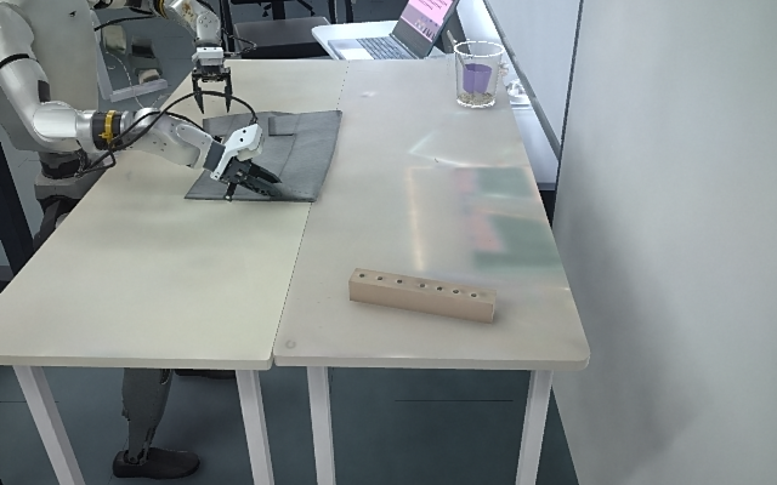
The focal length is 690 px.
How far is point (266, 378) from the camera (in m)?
1.911
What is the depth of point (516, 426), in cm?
175.8
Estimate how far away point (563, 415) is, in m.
1.747
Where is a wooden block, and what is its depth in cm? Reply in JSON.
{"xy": [431, 301], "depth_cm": 89.3}
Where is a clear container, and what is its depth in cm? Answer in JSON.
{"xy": [486, 69], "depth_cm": 146.8}
